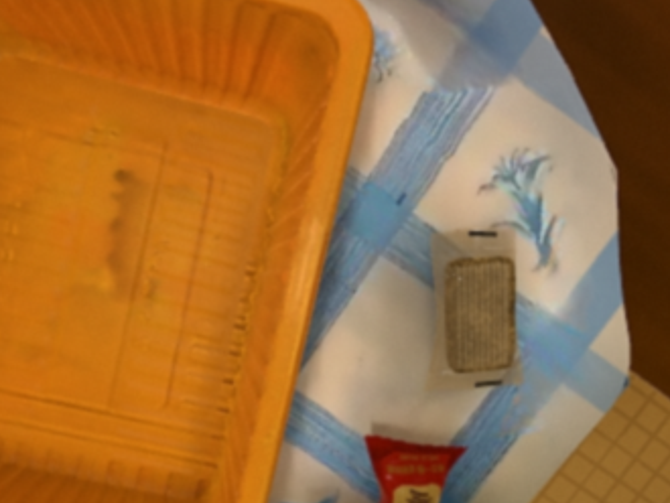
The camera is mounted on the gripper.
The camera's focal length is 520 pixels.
Give your best guess for how wide the ridged rectangular snack @ (463,309) is.
(A) 0.7 inches
(B) 0.4 inches
(C) 0.2 inches
(D) 1.6 inches
D

Measure longest side of the ridged rectangular snack @ (463,309).
(A) 3.3 inches
(B) 1.7 inches
A

How far is the orange plastic tray from where the picture was taken?
(A) 5.8 inches
(B) 19.4 inches
(C) 10.6 inches
C

